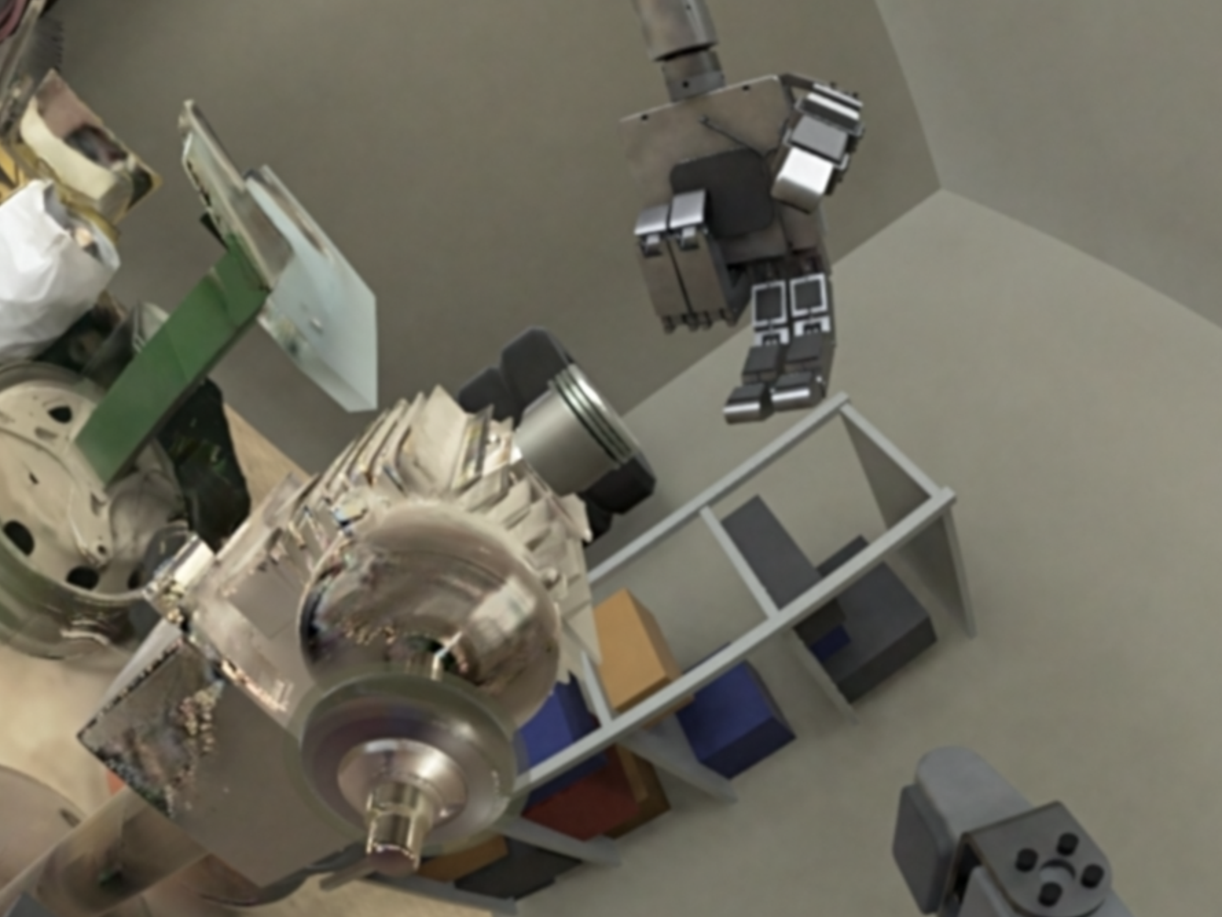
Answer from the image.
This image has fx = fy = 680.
> the silver metal engine piston at (x=587, y=443), width
Give it in centimetres.
5.7 centimetres.
> Say which is more distant from the camera: the silver metal engine piston at (x=587, y=443) or the finned motor at (x=450, y=528).
The silver metal engine piston.
